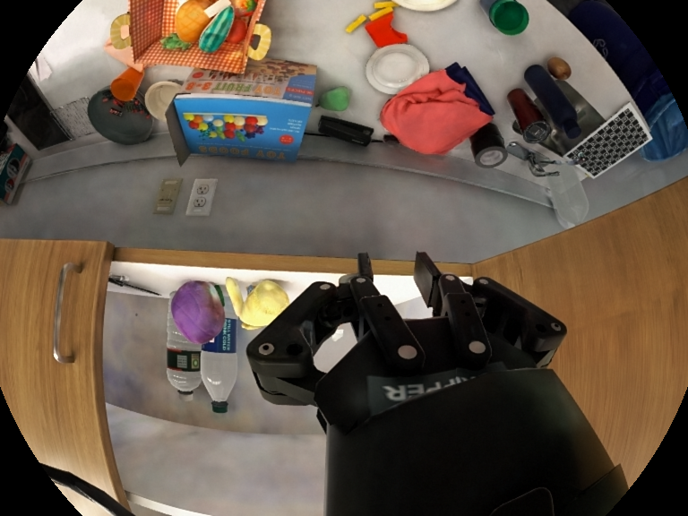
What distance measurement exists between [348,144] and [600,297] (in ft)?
2.37

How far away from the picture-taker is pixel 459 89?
0.49 metres

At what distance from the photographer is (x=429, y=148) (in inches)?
26.39

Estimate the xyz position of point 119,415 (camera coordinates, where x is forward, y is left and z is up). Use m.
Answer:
(0.331, 0.511, -0.358)

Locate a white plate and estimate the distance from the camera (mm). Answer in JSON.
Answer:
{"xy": [399, 64], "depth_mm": 469}

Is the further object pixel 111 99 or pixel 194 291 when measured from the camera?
pixel 111 99

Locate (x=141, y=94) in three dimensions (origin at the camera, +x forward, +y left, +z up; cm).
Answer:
(43.3, 56.0, 45.2)

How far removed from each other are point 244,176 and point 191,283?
44.3 centimetres

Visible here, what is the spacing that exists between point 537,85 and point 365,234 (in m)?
0.61

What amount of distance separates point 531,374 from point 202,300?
0.32 m

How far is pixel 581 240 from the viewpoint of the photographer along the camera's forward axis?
0.17 meters

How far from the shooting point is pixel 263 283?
27.2cm

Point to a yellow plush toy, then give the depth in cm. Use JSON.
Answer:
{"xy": [266, 310], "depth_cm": 26.4}

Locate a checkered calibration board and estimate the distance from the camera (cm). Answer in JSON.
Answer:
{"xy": [601, 142], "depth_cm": 53.1}

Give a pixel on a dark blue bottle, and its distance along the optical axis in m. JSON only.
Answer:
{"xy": [558, 111], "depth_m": 0.347}

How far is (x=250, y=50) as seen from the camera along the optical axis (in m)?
0.34

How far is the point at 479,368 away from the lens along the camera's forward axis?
0.07 metres

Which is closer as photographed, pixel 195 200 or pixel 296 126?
pixel 296 126

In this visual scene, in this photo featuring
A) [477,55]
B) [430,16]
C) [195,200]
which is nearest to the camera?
[430,16]

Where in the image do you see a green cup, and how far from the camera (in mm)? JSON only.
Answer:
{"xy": [503, 23], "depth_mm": 273}

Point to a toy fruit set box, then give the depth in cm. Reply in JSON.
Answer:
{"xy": [261, 95], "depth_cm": 40.0}

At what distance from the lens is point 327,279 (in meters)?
0.28

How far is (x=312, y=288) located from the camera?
120mm
